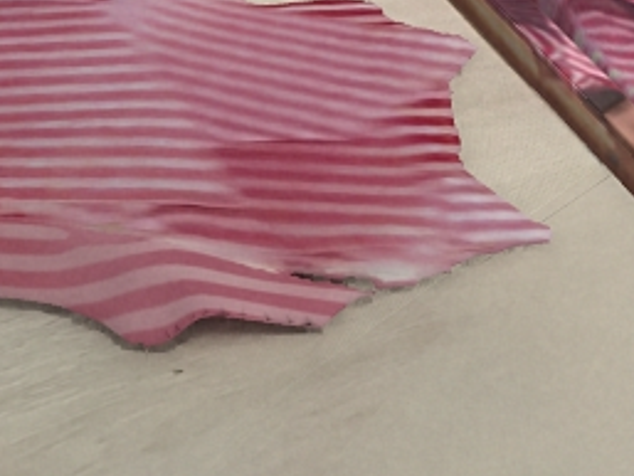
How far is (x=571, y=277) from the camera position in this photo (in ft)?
1.750

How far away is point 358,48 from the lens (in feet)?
2.103

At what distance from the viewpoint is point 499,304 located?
517 mm

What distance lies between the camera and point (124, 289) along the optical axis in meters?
0.492

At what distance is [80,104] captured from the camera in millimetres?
566

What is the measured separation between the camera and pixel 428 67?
2.088 feet

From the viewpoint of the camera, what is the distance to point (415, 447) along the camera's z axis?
18.07 inches

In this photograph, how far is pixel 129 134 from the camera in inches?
21.81

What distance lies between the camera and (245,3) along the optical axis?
66.0cm
